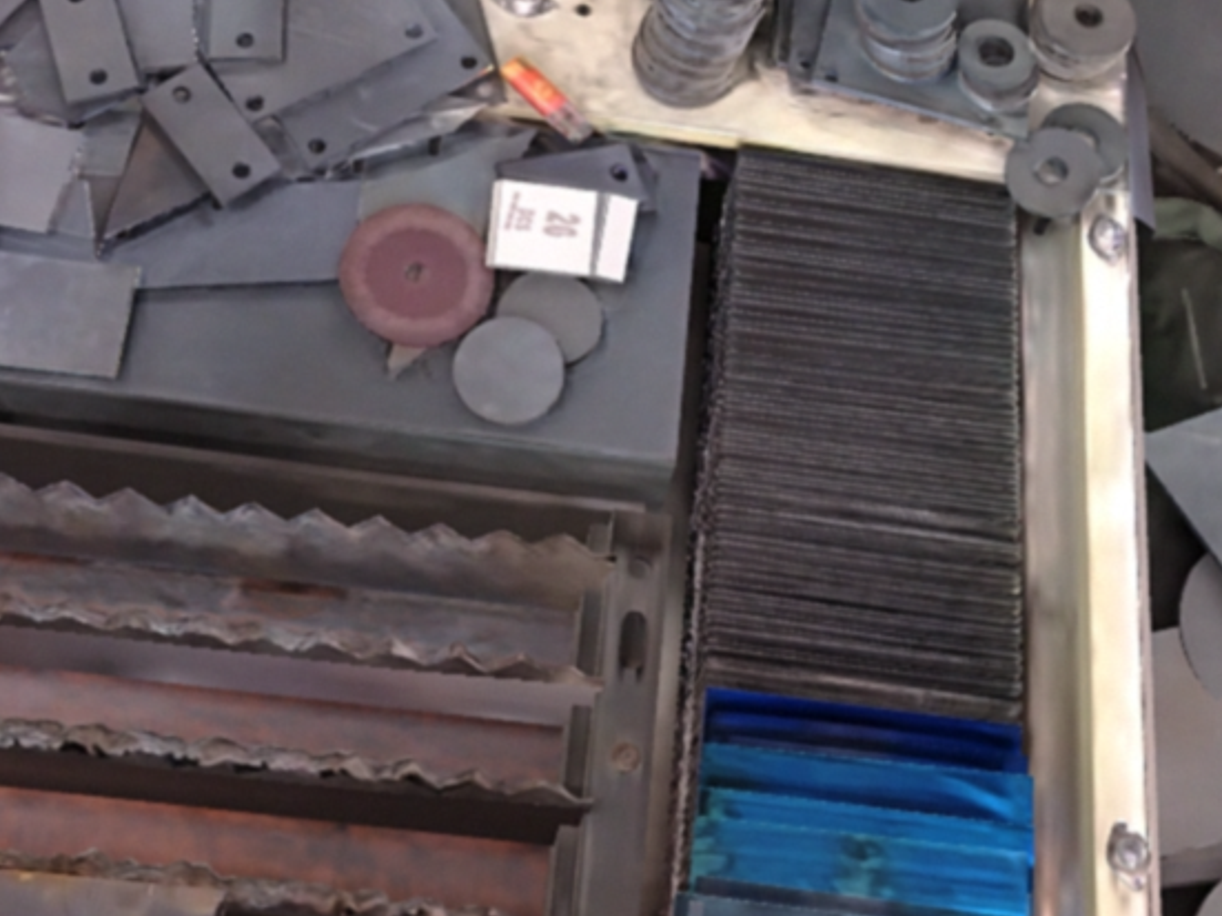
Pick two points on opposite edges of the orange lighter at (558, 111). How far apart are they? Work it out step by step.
Physical size ≈ 8.0 cm
Edges: (509, 62), (585, 138)
Apparent size = √((585 − 509)² + (138 − 62)²) = 107 px
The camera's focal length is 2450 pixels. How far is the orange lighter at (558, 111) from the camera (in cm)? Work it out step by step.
Distance = focal length × physical size / apparent size = 2450 × 8.0 / 107 = 183.2 cm
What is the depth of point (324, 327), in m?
1.670
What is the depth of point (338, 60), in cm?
173.6
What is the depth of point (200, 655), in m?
1.567
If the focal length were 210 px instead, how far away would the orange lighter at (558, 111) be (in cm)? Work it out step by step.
Distance = focal length × physical size / apparent size = 210 × 8.0 / 107 = 15.7 cm
